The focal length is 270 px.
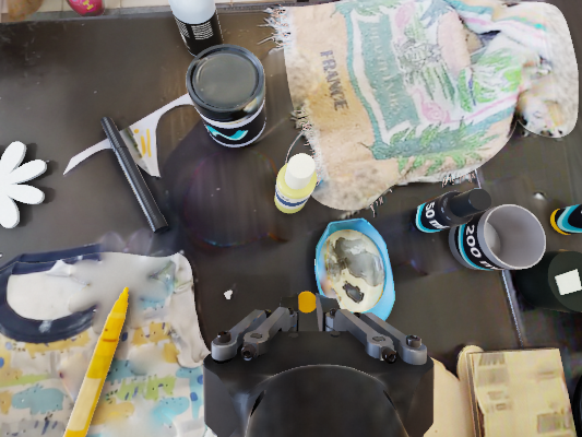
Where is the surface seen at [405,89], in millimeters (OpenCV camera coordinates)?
(145, -163, 341)

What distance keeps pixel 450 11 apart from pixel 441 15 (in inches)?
0.63

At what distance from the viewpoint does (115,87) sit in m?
0.322

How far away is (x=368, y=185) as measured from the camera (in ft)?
1.029

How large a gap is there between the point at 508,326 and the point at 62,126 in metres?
0.540

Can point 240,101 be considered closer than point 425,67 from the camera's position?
Yes

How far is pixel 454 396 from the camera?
0.271m

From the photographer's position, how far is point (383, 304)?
0.267 meters

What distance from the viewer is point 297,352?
11.5 cm

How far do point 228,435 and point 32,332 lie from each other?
0.910 ft

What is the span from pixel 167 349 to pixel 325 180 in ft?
0.777

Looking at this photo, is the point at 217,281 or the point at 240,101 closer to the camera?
the point at 240,101

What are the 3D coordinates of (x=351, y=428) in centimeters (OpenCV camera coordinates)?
(1.3, 4.6, 6.0)

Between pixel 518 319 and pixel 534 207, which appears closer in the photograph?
pixel 518 319

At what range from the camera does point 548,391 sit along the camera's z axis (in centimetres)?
27.1

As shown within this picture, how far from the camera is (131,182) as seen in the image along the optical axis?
0.285 metres

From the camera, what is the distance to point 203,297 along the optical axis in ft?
0.918
